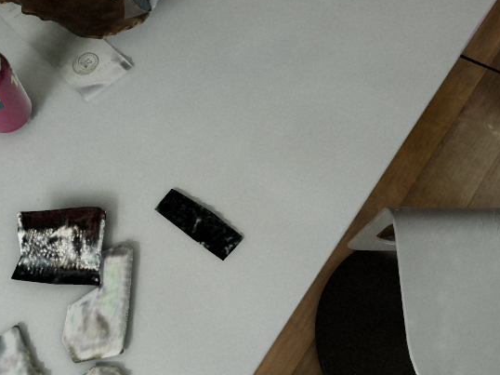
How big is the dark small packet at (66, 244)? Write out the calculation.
Physical size ≈ 9.4 cm
Edge pixels: (19, 240), (101, 247)
Apparent size = √((101 - 19)² + (247 - 240)²) = 82 px
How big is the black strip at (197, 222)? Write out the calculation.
Physical size ≈ 10.8 cm
Edge pixels: (164, 197), (233, 249)
Apparent size = √((233 - 164)² + (249 - 197)²) = 86 px
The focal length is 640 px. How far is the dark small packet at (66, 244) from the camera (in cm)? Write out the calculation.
Depth = focal length × physical size / apparent size = 640 × 9.4 / 82 = 73.4 cm
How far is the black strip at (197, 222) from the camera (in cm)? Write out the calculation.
Depth = focal length × physical size / apparent size = 640 × 10.8 / 86 = 80.4 cm
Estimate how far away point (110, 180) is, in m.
0.81
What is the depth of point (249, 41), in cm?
89.2
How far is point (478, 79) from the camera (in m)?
1.70
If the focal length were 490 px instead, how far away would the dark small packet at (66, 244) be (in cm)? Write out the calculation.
Depth = focal length × physical size / apparent size = 490 × 9.4 / 82 = 56.2 cm
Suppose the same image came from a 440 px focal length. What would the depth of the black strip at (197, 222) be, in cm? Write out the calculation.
Depth = focal length × physical size / apparent size = 440 × 10.8 / 86 = 55.3 cm
